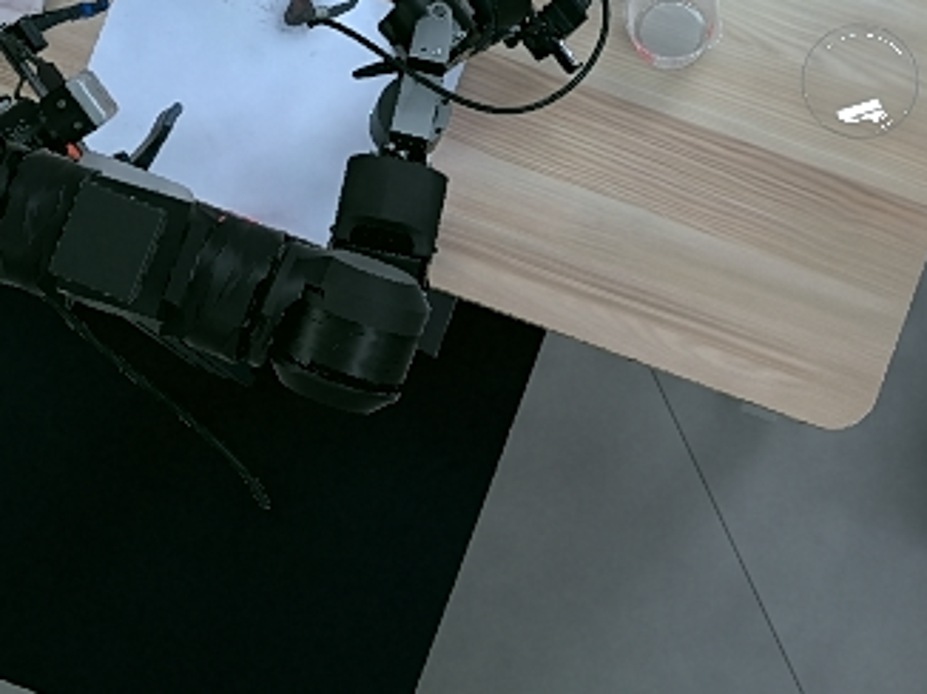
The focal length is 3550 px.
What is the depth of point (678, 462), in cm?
365.8
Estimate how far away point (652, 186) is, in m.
2.934
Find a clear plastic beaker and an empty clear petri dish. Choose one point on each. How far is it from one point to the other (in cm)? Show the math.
Clear plastic beaker: at (663, 35), depth ~ 293.9 cm
Empty clear petri dish: at (854, 95), depth ~ 292.1 cm
Difference across the image ~ 16.3 cm
Depth difference = 293.9 - 292.1 = 1.8 cm
Straight-line distance = sqrt(difference across the image**2 + depth difference**2) = sqrt(16.3**2 + 1.8**2) = 16.4 cm
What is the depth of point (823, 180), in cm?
292.1
